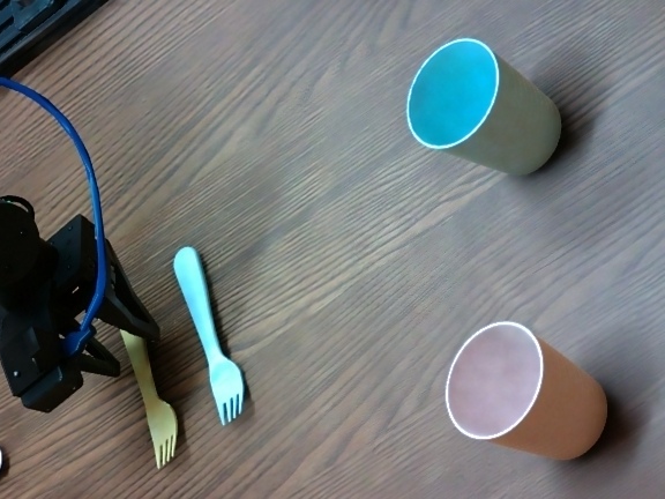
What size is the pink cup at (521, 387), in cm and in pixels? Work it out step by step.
True size ~ 10.1 cm
Edge pixels: (450, 368), (607, 411)
Apparent size = sqrt((607 - 450)**2 + (411 - 368)**2) = 163 px
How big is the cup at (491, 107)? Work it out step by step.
True size ~ 10.2 cm
Edge pixels: (414, 79), (560, 132)
Apparent size = sqrt((560 - 414)**2 + (132 - 79)**2) = 155 px
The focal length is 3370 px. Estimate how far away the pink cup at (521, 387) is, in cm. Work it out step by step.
Distance from the camera = focal length * true size / apparent size = 3370 * 10.1 / 163 = 208.8 cm
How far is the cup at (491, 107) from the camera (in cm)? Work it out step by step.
Distance from the camera = focal length * true size / apparent size = 3370 * 10.2 / 155 = 221.8 cm
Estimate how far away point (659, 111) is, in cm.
217.5
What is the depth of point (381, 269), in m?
2.300
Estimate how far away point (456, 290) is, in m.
2.246
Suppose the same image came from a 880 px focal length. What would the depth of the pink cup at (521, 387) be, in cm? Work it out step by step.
Distance from the camera = focal length * true size / apparent size = 880 * 10.1 / 163 = 54.5 cm
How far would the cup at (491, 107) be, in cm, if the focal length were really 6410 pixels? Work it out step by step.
Distance from the camera = focal length * true size / apparent size = 6410 * 10.2 / 155 = 421.8 cm
